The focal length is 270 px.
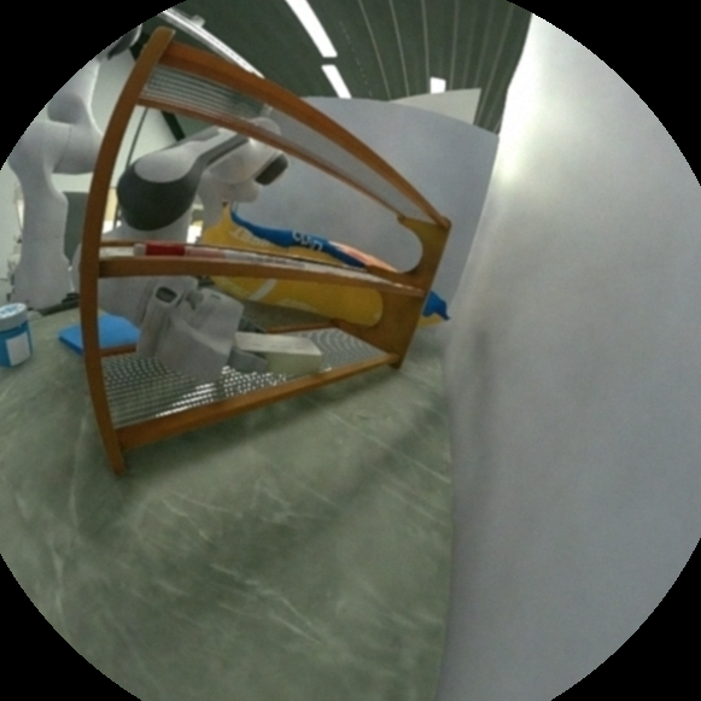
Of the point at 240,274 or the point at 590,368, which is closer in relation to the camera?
the point at 590,368

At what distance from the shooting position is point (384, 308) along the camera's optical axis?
20.82 inches

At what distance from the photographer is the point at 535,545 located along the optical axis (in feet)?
0.322

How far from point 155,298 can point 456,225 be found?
0.988 metres

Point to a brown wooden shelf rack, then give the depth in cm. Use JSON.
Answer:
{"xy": [134, 389], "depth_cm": 21.2}

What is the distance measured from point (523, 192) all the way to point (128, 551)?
63.0cm

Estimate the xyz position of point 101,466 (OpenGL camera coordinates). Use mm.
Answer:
(-202, -91, -141)

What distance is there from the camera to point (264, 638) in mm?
85

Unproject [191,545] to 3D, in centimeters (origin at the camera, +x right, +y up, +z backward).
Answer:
(-10.5, -12.8, -12.5)

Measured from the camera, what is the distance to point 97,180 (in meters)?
0.073

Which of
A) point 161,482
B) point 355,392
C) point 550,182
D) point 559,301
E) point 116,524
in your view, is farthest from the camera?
point 355,392

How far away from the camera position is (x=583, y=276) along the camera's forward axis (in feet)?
0.481

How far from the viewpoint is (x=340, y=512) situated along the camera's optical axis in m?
0.195

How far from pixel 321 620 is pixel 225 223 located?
504mm

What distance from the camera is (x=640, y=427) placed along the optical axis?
2.60 inches

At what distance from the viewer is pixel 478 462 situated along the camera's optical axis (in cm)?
23.3

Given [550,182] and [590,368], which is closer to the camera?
[590,368]

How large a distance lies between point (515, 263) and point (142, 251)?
16.33 inches
